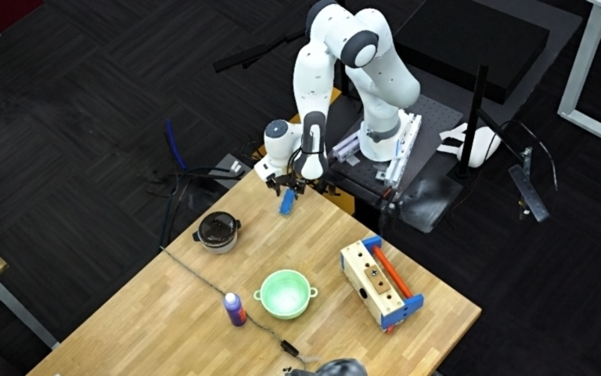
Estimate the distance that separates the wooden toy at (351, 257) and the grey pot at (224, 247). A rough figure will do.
0.4 m
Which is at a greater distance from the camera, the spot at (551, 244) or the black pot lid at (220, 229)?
The spot at (551, 244)
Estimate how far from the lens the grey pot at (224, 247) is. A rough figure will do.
2.2 m
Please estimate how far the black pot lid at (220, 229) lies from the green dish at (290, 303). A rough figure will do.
0.3 m
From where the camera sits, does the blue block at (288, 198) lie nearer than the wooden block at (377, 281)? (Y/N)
N
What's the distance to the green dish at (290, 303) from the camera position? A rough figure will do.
2.1 m
